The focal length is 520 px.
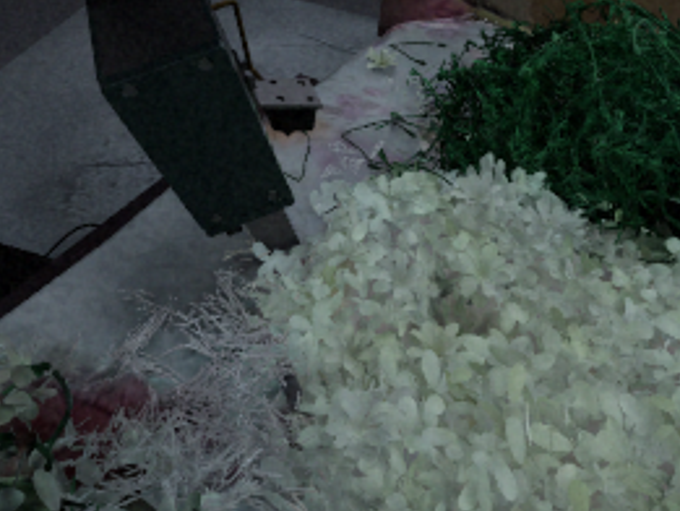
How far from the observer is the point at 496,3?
2.069ft

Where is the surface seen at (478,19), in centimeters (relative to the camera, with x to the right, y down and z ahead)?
(18.3, -29.1, 64.2)

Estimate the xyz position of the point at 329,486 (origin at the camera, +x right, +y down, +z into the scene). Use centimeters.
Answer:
(-0.1, 10.1, 22.5)

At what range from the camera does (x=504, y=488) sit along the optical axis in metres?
0.186

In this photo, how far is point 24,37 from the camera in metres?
2.079

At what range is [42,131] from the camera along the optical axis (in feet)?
5.685

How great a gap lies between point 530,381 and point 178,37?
8.22 inches

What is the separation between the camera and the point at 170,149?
0.708 ft

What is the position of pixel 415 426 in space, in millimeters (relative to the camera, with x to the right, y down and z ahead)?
(38, 78, 228)

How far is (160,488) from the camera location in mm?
214

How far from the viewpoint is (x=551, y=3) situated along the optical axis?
0.601 meters

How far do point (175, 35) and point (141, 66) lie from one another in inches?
0.73

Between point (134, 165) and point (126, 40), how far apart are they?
1546mm

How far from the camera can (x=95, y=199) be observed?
1.554 metres

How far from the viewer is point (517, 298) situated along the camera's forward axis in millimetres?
274

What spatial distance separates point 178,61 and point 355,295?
15.2 centimetres
